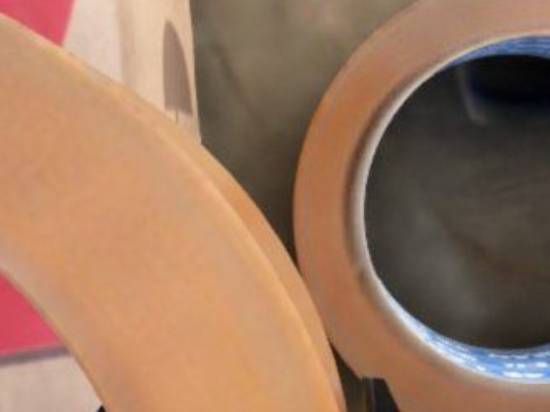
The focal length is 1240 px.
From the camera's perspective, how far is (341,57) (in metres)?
0.310

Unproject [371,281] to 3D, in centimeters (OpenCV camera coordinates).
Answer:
(2.0, 1.6, 26.4)

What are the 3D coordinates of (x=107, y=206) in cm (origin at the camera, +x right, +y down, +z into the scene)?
(-1.3, 0.0, 9.6)

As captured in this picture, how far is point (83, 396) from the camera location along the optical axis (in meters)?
0.209

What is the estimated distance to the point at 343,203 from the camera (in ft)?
0.865

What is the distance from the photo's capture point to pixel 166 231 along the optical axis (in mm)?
96

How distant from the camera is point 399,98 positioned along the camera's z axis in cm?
26.3

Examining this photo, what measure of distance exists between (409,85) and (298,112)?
53 millimetres

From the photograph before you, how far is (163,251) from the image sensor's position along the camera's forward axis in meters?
0.096

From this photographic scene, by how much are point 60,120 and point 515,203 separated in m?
0.226

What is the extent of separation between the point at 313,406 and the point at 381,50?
175 millimetres

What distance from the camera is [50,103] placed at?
0.315 ft

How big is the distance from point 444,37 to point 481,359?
0.076m

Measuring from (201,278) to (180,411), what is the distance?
1.0 cm

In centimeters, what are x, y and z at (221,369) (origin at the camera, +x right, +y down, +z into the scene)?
(-0.4, 1.3, 9.6)

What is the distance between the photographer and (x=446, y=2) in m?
0.262

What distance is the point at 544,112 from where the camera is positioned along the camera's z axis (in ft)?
1.011
